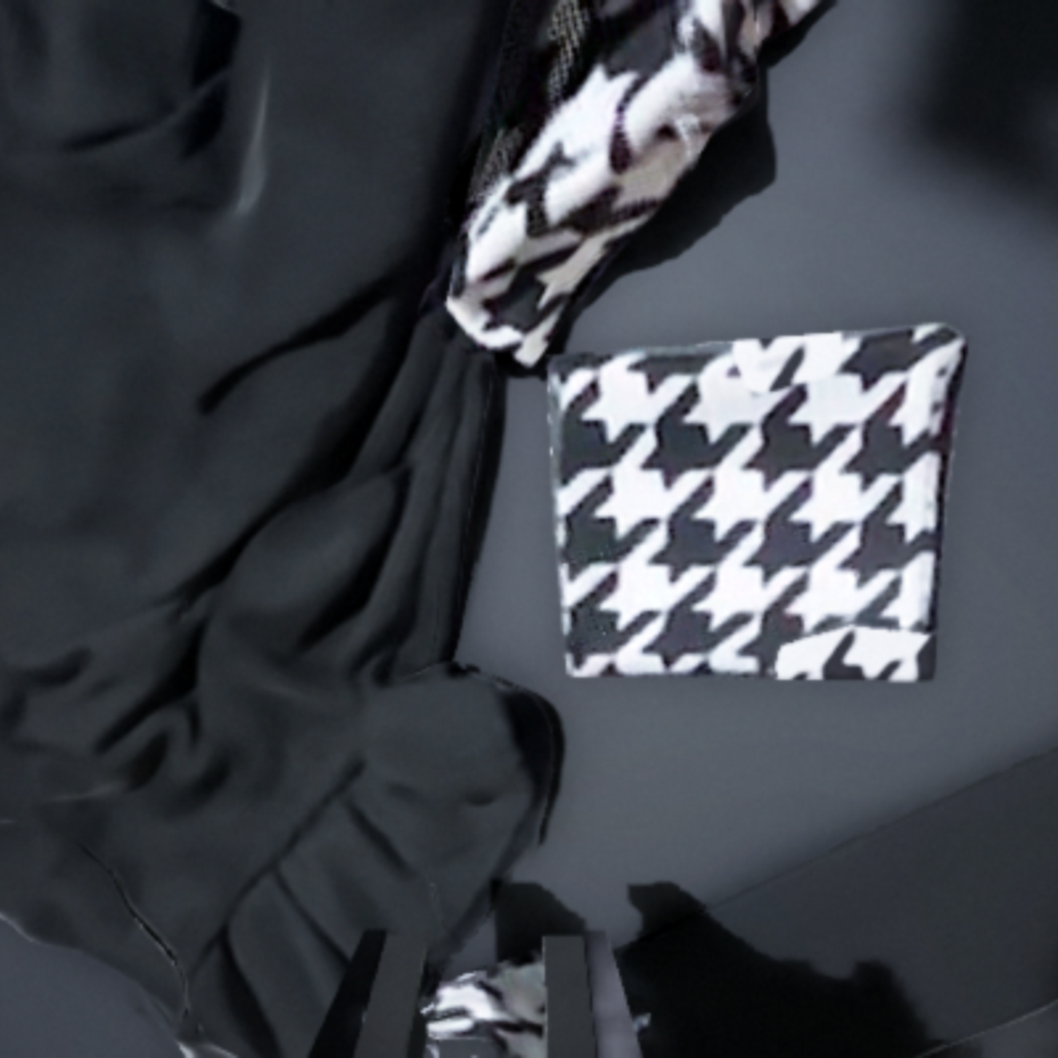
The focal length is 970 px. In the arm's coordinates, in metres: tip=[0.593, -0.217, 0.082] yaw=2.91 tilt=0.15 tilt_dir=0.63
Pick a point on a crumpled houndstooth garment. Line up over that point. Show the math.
Crumpled houndstooth garment: pixel (675, 70)
Spot straight below the gripper: (518, 826)
Gap right in the image ≈ 0.033 m
Gap up in the image ≈ 0.169 m
Image right, in the arm's axes = (cos(yaw), sin(yaw)) = (cos(2.91), sin(2.91)) = (-0.973, 0.230)
Image up, in the arm's axes = (-sin(yaw), cos(yaw)) = (-0.230, -0.973)
Move = gap right * image right + gap up * image up = 0.033 * (-0.973, 0.230) + 0.169 * (-0.230, -0.973) = (-0.071, -0.157) m
Target = tip + move = (0.593, -0.217) + (-0.071, -0.157) = (0.522, -0.374) m
Distance to move = sqrt((-0.071)^2 + (-0.157)^2) = 0.172 m
Lined up to begin with (within 0.02 m)? 0.172 >= 0.02, so no
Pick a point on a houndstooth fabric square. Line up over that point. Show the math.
Houndstooth fabric square: pixel (667, 546)
Spot straight below the gripper: (518, 826)
Gap right in the image ≈ 0.035 m
Gap up in the image ≈ 0.072 m
Image right, in the arm's axes = (cos(yaw), sin(yaw)) = (cos(2.91), sin(2.91)) = (-0.973, 0.230)
Image up, in the arm's axes = (-sin(yaw), cos(yaw)) = (-0.230, -0.973)
Move = gap right * image right + gap up * image up = 0.035 * (-0.973, 0.230) + 0.072 * (-0.230, -0.973) = (-0.051, -0.062) m
Target = tip + move = (0.593, -0.217) + (-0.051, -0.062) = (0.542, -0.279) m
Distance to move = sqrt((-0.051)^2 + (-0.062)^2) = 0.080 m
Lined up to begin with (within 0.02 m)? 0.080 >= 0.02, so no
